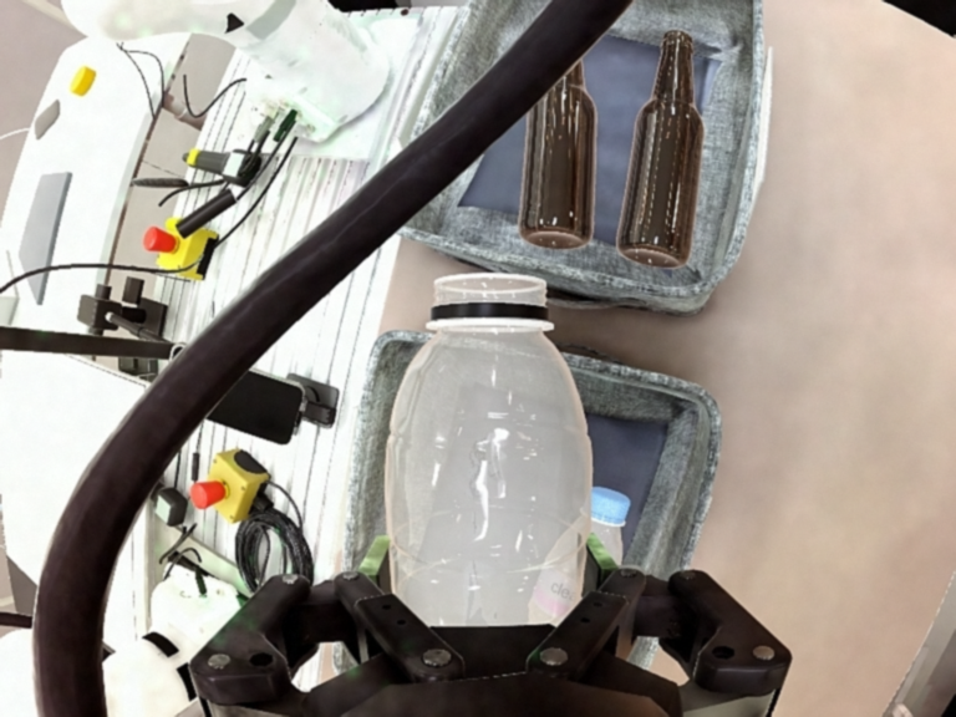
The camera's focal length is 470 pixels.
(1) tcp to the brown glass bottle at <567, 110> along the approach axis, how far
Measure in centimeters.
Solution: About 10.5 cm along the axis.
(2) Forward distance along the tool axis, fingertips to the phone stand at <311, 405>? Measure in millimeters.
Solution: Roughly 352 mm ahead of the tips.
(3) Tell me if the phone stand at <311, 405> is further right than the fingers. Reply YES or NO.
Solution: NO
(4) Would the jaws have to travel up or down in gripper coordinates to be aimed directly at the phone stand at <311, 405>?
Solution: It's up in the gripper's frame.
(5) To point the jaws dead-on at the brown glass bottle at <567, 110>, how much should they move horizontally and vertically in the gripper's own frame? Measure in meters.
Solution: Move 0.058 m right and 0.253 m up.
